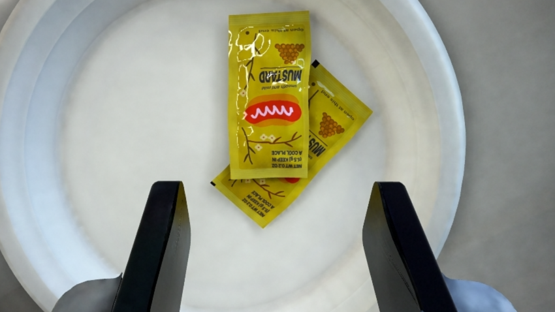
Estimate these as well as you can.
Query: What's the range from the camera to pixel 301,299? (Unit: cm) No need to be exact.
Result: 22
Query: Let me know how far beyond pixel 97,303 pixel 63,164 sits along the viewing direction. (Unit: cm) No need to be exact.
Result: 13
Query: What's the z-distance of the yellow sachets at 254,55 from the camera? (Unit: cm) No need to be exact.
Result: 19
Query: How far does pixel 211,200 lie from the point of view of this shot? (Unit: cm) No need to be exact.
Result: 21
Query: is the camera less than 30 centimeters away from pixel 367,39
Reply YES or NO.
Result: YES
Query: Measure how far the yellow sachets at 254,55 and pixel 301,299 are from each other. (Unit: cm) No need to be exact.
Result: 13
Query: In this picture, how far from the camera is pixel 260,162? (Unit: cm) No need to be exact.
Result: 20
Query: Give me the depth of pixel 8,153. (Unit: cm) No need to be exact.
Result: 19
